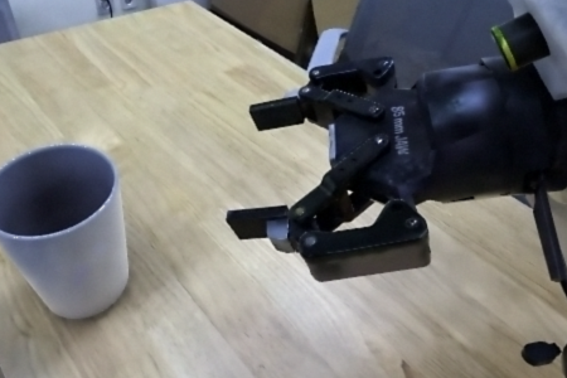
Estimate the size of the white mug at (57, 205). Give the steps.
Physical size ≈ 13.7 cm
Opposite edges: (20, 155), (122, 291)
Apparent size = √((122 − 20)² + (291 − 155)²) = 170 px
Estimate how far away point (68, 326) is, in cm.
31.5
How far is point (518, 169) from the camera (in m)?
0.18
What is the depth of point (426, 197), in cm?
19.9
